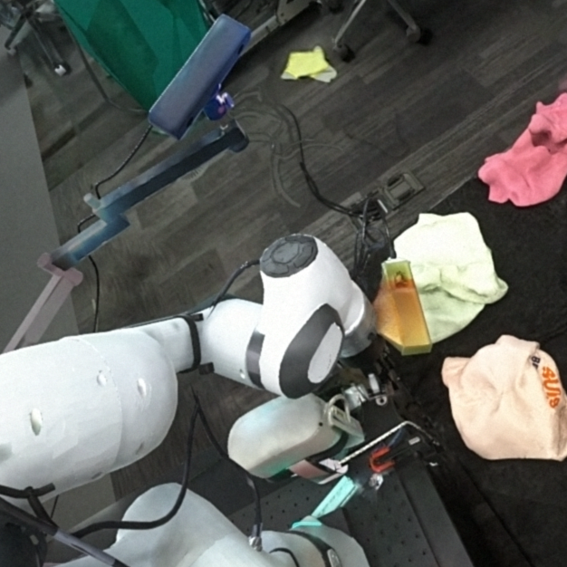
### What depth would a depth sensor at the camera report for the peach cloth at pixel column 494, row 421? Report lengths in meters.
0.821 metres

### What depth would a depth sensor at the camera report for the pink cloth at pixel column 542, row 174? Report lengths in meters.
0.989 metres

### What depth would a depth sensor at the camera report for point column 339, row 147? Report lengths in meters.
2.466 metres

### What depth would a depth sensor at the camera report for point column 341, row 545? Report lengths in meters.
0.839 metres

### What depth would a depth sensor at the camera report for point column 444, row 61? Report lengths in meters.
2.401 metres

